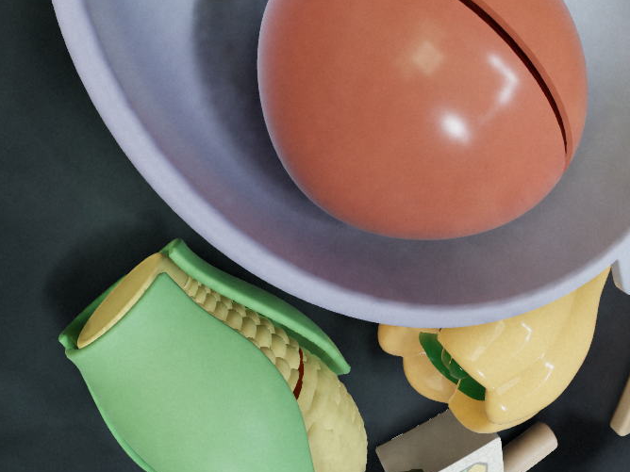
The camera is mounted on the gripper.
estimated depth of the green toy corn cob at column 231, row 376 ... 7.9 cm
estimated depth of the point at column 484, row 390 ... 10.5 cm
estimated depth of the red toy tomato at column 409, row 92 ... 5.0 cm
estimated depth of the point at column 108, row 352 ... 7.7 cm
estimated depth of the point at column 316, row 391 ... 9.7 cm
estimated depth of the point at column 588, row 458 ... 21.9 cm
